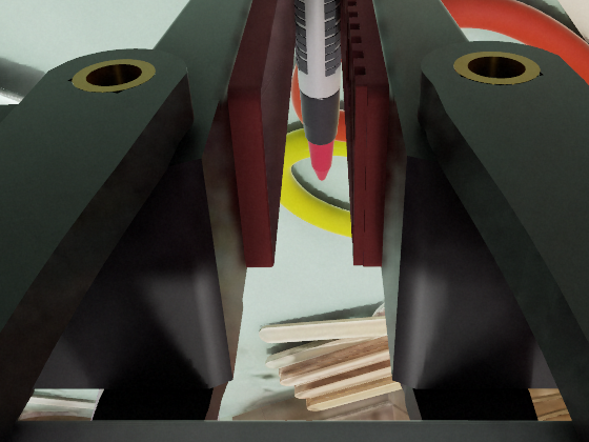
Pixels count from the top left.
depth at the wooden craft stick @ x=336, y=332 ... 30 centimeters
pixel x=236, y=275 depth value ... 6 centimeters
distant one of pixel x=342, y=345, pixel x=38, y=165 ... pixel x=342, y=345
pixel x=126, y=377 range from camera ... 6 centimeters
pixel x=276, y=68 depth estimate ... 8 centimeters
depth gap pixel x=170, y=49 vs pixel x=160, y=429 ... 4 centimeters
